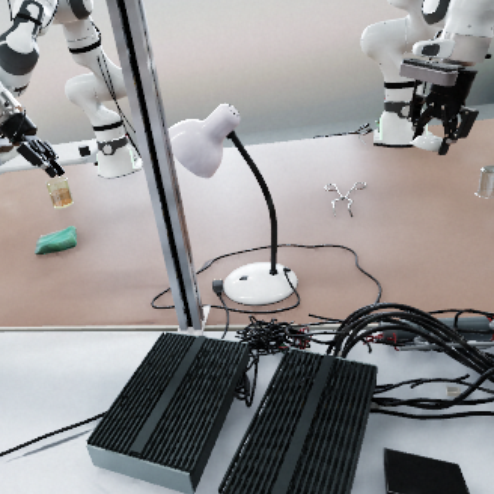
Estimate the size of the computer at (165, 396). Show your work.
Actual span ≈ 22.9 cm
Edges: (135, 478), (190, 334)
Apparent span = √((190 − 135)² + (478 − 334)²) = 154 px
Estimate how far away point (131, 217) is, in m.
1.350
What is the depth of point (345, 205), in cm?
117.0
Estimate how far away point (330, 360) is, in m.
0.618
